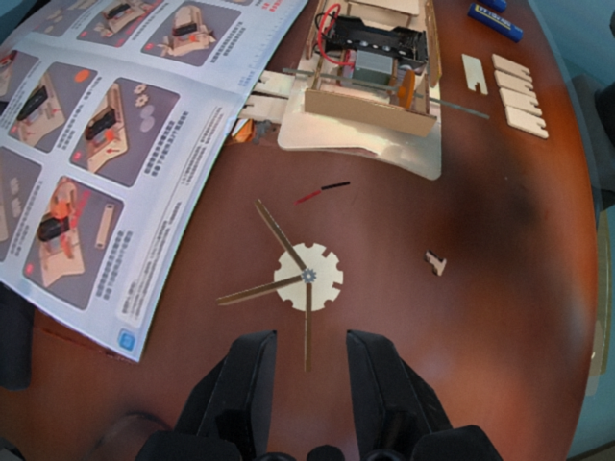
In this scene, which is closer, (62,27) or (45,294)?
(45,294)

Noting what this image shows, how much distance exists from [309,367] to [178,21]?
204 mm

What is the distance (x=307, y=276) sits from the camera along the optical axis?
0.123 meters

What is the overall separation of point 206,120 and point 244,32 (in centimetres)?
6.8

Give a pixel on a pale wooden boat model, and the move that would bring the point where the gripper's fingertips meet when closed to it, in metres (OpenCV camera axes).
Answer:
(367, 106), offset (0.027, -0.095, 0.031)

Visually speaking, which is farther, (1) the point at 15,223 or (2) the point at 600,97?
(2) the point at 600,97

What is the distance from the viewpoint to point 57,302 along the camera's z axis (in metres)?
0.108

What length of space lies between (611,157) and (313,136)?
0.911ft

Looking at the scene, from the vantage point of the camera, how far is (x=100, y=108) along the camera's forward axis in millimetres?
127

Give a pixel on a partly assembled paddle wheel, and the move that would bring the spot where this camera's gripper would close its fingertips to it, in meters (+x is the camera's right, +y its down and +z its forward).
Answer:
(307,290), offset (-0.001, -0.014, 0.013)

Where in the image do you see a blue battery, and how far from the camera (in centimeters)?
(491, 21), 17.2 centimeters

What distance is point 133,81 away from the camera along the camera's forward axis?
134mm

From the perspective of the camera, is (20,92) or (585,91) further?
(585,91)

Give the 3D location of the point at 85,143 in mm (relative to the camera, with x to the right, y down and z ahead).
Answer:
(-115, -45, 123)

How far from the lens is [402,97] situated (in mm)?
138

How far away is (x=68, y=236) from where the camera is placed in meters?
0.115

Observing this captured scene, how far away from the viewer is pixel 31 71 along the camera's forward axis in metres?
0.117

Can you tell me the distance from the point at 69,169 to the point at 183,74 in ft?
0.260

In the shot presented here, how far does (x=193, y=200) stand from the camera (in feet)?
0.435

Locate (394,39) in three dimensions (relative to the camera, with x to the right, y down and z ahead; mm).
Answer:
(55, -122, 162)
